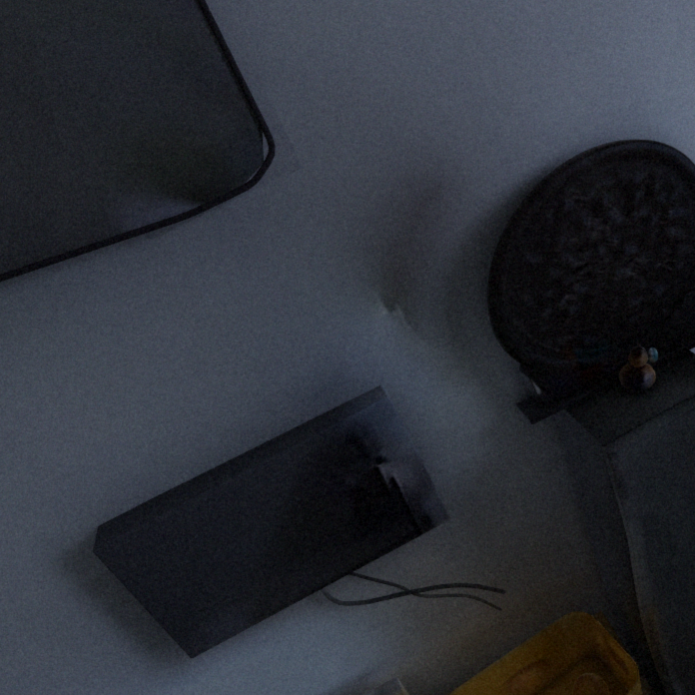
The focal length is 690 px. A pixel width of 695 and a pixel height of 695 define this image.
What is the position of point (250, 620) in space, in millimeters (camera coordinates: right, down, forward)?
(-150, 427, 1068)

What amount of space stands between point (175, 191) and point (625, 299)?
61.2cm

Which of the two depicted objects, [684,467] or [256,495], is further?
[256,495]

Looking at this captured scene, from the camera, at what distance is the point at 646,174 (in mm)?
906

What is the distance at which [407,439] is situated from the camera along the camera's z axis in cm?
100.8

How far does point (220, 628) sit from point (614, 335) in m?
0.746

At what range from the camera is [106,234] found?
2.863 feet

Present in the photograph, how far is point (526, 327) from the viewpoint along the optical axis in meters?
0.949

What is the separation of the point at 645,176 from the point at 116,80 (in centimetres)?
64.9

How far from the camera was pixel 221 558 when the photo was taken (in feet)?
3.346

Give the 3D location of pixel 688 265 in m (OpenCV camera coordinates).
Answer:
(0.490, -0.118, 0.954)

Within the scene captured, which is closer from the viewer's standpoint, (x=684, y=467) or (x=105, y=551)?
(x=684, y=467)

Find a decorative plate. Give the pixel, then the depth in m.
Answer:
(593, 254), 0.929 m

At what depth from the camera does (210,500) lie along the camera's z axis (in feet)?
3.230

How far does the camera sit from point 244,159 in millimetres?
862

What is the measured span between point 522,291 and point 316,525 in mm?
459

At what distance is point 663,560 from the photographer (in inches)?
37.20
